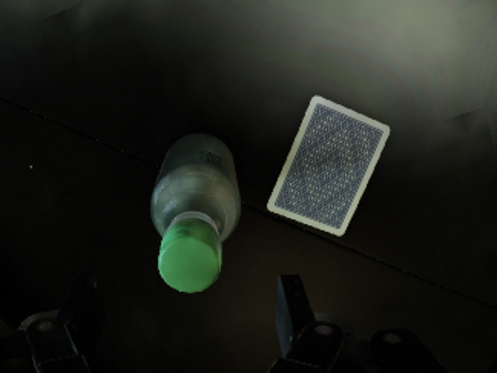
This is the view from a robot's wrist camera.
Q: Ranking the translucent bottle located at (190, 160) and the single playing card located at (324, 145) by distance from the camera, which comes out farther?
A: The single playing card.
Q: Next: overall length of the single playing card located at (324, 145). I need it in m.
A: Around 0.089 meters.
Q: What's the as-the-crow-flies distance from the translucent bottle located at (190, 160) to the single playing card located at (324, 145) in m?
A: Around 0.125 meters.
